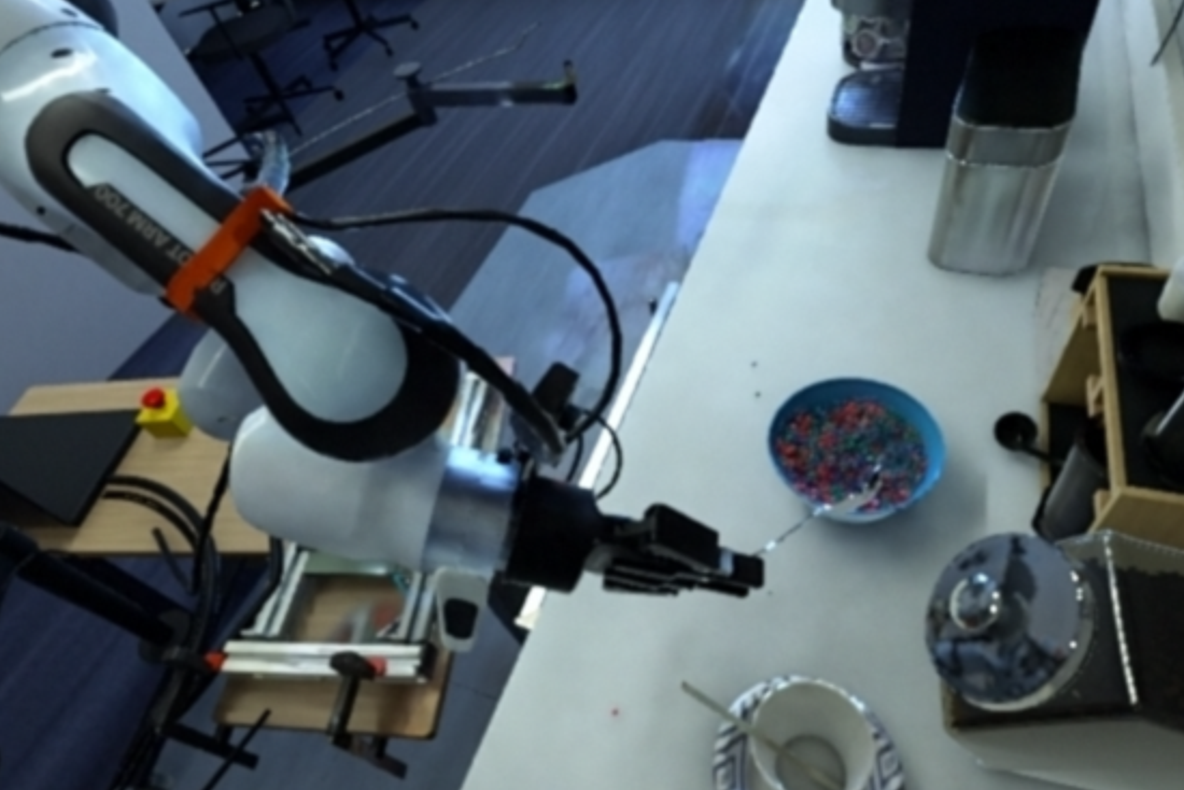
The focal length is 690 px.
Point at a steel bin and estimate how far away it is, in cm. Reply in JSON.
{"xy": [1034, 113], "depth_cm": 76.8}
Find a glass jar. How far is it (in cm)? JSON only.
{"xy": [1161, 612], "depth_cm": 45.2}
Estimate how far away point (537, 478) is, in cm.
46.1
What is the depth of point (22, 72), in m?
0.374
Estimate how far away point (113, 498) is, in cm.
116.3
